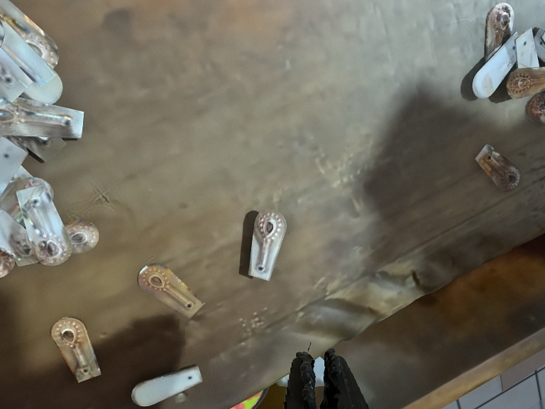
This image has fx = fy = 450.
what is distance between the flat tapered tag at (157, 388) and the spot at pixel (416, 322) ~25.5 cm
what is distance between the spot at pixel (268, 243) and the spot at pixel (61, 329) ~8.1 cm
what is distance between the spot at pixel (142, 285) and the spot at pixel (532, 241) ~37.4 cm
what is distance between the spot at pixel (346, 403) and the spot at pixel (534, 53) ~16.0 cm
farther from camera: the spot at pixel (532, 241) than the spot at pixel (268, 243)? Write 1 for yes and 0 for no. 1
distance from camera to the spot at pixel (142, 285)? ~16.7 cm
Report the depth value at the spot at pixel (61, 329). ~16.3 cm
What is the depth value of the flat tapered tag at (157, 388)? ~18.0 cm
